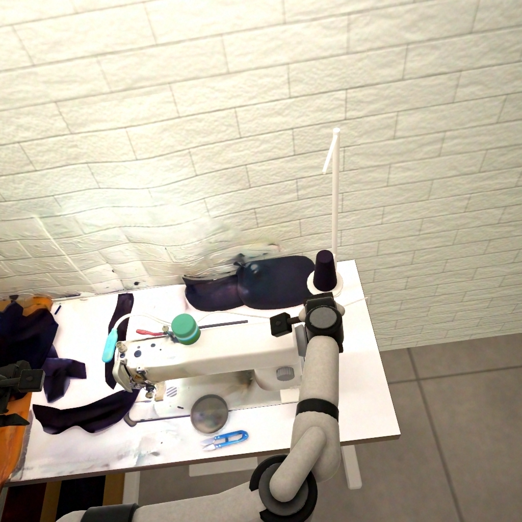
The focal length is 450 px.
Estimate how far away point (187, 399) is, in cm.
117.5
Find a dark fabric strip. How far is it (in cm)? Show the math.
Position in the image: (52, 393)
Endpoints: (54, 376), (60, 398)
Size in the image = √((60 - 54)² + (398 - 376)²) = 23 px
Real size ≈ 6.4 cm
Distance = focal length × real size / size in the image = 450 × 6.4 / 23 = 125.2 cm
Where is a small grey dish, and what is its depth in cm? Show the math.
Position in the image: (208, 421)
Endpoints: (209, 394), (209, 433)
Size in the image = 433 - 394 = 39 px
Real size ≈ 9.8 cm
Distance = focal length × real size / size in the image = 450 × 9.8 / 39 = 113.1 cm
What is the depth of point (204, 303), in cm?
129.7
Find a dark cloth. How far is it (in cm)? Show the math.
Position in the image: (276, 289)
Endpoints: (247, 262), (252, 308)
Size in the image = √((252 - 247)² + (308 - 262)²) = 46 px
Real size ≈ 13.6 cm
Distance = focal length × real size / size in the image = 450 × 13.6 / 46 = 133.0 cm
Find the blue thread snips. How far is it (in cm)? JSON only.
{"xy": [210, 441], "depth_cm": 110.1}
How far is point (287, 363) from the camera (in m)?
1.03
